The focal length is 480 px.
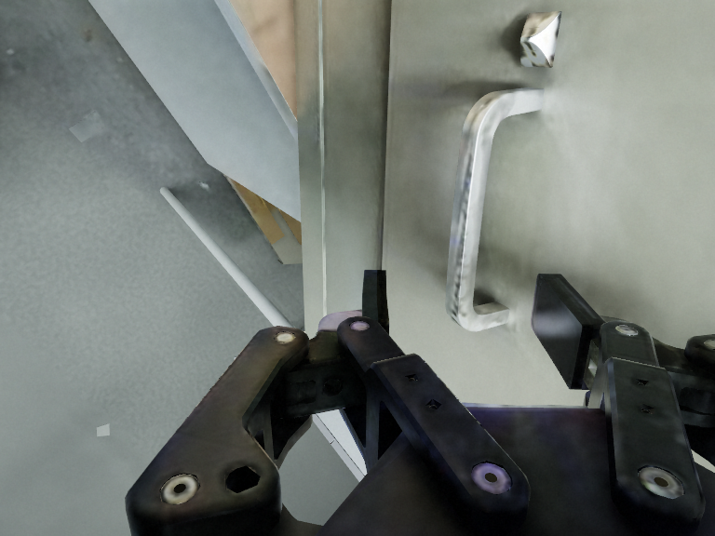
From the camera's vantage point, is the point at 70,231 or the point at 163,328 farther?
the point at 163,328

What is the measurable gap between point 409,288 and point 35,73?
1055 millimetres

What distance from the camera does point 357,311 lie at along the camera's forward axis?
0.476 ft

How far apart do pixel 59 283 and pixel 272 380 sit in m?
1.23

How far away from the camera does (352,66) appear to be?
28.2 centimetres

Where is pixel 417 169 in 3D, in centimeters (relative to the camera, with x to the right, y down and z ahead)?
(2.9, -4.8, 23.5)

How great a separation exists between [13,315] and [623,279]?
4.224ft

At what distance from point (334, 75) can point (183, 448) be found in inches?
10.47

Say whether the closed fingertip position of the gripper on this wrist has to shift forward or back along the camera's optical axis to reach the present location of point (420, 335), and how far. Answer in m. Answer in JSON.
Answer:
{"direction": "forward", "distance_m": 0.089}

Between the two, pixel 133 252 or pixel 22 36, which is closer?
pixel 22 36

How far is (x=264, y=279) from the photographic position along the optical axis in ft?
4.62

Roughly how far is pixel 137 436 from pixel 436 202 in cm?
141.7

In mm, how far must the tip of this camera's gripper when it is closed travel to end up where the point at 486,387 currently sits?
73

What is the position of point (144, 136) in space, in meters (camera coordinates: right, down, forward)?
(-0.492, -0.305, 1.109)

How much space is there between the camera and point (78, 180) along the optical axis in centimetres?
107.1

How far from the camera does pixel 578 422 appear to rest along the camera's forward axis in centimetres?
9.5

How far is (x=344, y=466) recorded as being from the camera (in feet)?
6.19

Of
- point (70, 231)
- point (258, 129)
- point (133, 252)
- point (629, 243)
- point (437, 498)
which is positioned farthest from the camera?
point (133, 252)

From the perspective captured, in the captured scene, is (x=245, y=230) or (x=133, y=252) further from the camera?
(x=245, y=230)

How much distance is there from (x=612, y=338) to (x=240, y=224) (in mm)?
1256

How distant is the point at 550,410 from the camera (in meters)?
0.10

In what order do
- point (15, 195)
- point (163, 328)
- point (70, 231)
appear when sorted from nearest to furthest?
point (15, 195)
point (70, 231)
point (163, 328)

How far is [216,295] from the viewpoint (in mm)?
1344

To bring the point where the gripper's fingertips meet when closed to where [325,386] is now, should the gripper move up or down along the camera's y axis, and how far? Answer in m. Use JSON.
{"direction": "down", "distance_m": 0.021}

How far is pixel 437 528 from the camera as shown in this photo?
72mm

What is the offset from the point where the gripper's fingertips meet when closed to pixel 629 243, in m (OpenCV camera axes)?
(0.050, -0.017, -0.021)

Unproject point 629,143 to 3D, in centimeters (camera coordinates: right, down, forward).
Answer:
(8.3, -3.8, 14.6)
